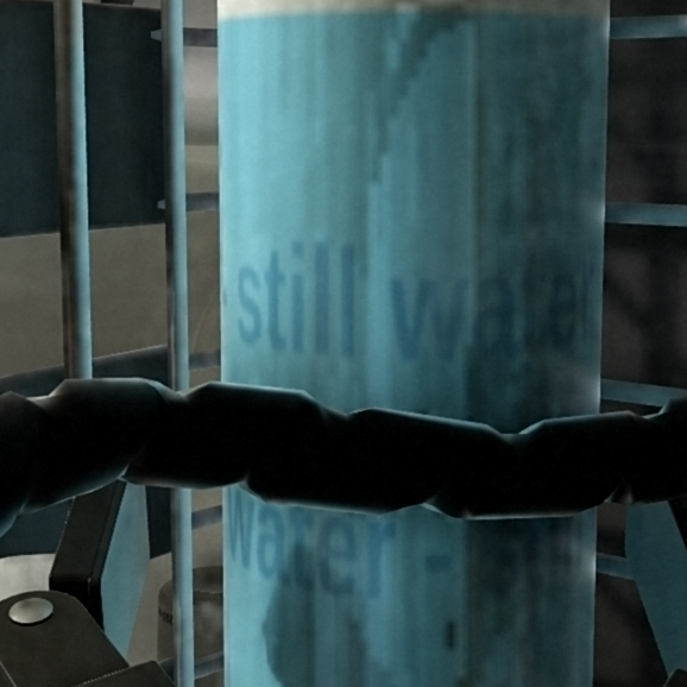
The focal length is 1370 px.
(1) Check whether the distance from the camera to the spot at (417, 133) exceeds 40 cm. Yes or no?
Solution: no
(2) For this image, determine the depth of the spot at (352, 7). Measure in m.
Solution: 0.182 m
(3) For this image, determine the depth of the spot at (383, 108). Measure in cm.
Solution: 18.3 cm
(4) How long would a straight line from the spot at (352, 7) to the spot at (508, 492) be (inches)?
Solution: 2.8 in
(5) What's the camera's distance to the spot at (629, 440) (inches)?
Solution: 6.2 in
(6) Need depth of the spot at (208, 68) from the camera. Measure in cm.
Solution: 34.7 cm
